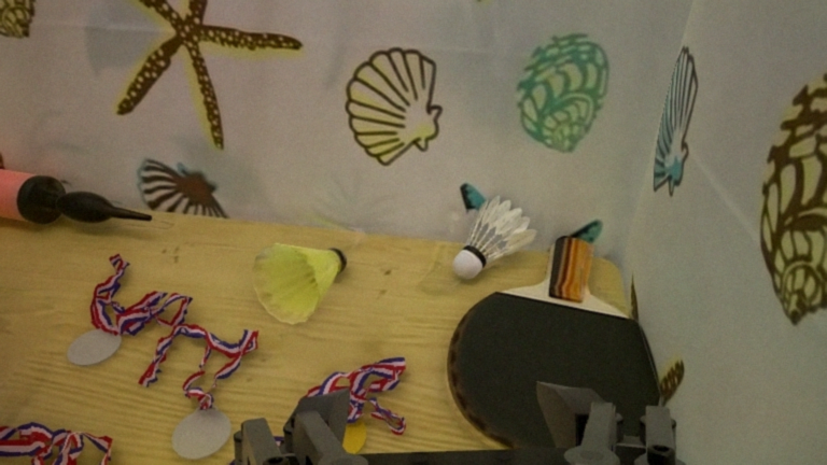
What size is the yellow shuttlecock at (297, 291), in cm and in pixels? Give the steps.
Actual size ≈ 6.7 cm
Endpoints: (295, 324), (300, 247)
Apparent size = √((300 - 295)² + (324 - 247)²) = 77 px
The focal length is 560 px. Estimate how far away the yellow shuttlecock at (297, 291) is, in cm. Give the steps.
Depth = focal length · actual size / apparent size = 560 · 6.7 / 77 = 48.7 cm
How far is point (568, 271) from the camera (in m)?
0.505
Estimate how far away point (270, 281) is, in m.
0.492
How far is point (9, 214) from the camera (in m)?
0.566
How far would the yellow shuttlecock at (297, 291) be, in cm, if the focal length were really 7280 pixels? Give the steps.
Depth = focal length · actual size / apparent size = 7280 · 6.7 / 77 = 633.5 cm
